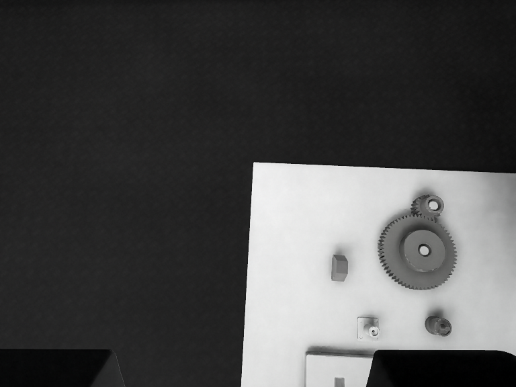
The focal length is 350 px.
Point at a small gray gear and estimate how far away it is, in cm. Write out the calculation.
Location: (421, 205)
Opposite edges: (413, 201), (442, 211)
Size in the image = √((442 − 413)² + (211 − 201)²) = 31 px
Actual size ≈ 2.6 cm
Depth = focal length × actual size ÷ size in the image = 350 × 2.6 ÷ 31 = 29.4 cm
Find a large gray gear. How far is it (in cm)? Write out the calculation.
Location: (406, 269)
Opposite edges: (378, 258), (453, 246)
Size in the image = √((453 − 378)² + (258 − 246)²) = 76 px
Actual size ≈ 6.3 cm
Depth = focal length × actual size ÷ size in the image = 350 × 6.3 ÷ 76 = 29.0 cm
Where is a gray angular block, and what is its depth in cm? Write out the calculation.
Location: (336, 271)
Opposite edges: (339, 255), (339, 281)
Size in the image = 281 − 255 = 26 px
Actual size ≈ 2.1 cm
Depth = focal length × actual size ÷ size in the image = 350 × 2.1 ÷ 26 = 28.3 cm
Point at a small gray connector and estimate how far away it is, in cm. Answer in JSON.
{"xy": [437, 329], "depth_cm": 27.0}
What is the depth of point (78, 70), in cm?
35.4
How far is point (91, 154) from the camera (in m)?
0.331
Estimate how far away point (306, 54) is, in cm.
35.7
